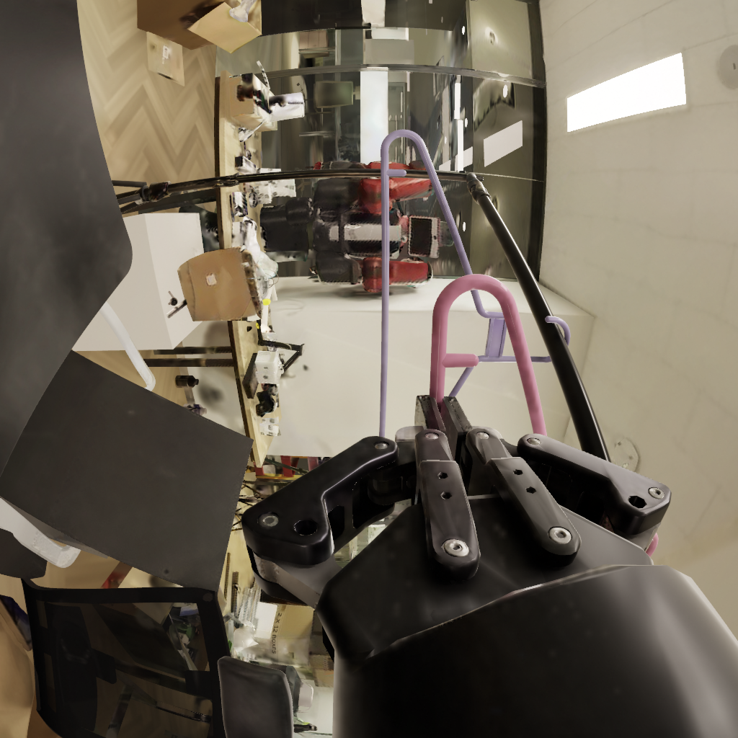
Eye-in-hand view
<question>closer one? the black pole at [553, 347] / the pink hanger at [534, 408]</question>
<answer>pink hanger</answer>
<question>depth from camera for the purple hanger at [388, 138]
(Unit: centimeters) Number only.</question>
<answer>27.1</answer>
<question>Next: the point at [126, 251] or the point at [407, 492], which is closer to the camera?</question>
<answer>point at [407, 492]</answer>
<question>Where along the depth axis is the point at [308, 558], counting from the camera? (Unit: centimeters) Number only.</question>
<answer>8.1</answer>
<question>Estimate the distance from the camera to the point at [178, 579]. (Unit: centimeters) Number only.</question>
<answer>62.0</answer>
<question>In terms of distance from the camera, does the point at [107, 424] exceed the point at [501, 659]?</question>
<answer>Yes.</answer>
